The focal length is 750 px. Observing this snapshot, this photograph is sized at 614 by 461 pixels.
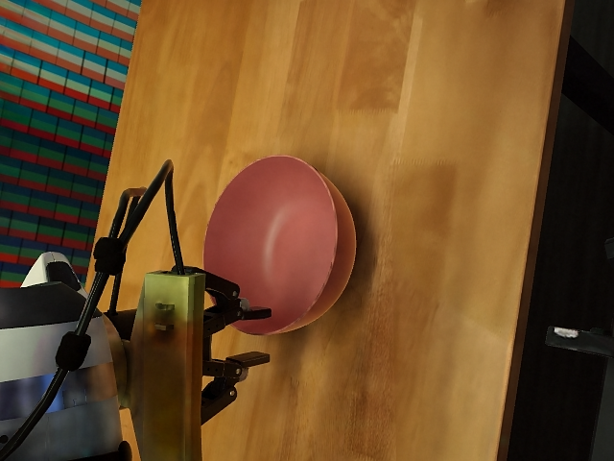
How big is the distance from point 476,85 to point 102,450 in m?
0.437

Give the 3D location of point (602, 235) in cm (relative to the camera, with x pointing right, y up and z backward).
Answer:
(51.1, -0.9, -129.3)

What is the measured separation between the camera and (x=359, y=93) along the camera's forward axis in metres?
0.737

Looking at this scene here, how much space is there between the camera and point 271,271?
0.764 m

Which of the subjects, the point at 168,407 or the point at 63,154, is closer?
the point at 168,407

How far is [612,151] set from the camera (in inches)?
51.47

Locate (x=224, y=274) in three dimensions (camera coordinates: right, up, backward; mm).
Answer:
(-83, -44, -753)

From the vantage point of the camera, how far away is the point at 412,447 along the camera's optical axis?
2.068 ft

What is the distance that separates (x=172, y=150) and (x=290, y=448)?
0.395 meters

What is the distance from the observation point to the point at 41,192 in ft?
3.855

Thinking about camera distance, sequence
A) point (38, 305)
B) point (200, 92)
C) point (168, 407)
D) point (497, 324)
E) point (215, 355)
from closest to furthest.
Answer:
point (38, 305) < point (168, 407) < point (497, 324) < point (215, 355) < point (200, 92)

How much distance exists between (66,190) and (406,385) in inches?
29.98

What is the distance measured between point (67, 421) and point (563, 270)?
3.624ft

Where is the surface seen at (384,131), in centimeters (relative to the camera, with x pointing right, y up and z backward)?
(7.3, 9.4, -70.9)

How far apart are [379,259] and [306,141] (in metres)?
0.161

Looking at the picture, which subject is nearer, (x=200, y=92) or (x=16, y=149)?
(x=200, y=92)

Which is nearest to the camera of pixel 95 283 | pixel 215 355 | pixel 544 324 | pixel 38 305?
pixel 95 283

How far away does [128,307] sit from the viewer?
914 millimetres

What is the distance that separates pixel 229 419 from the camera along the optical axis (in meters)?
0.771

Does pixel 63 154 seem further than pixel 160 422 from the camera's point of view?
Yes

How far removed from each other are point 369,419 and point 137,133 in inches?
19.82

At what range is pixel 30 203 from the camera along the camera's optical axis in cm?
116.2

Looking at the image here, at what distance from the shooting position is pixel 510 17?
0.643m
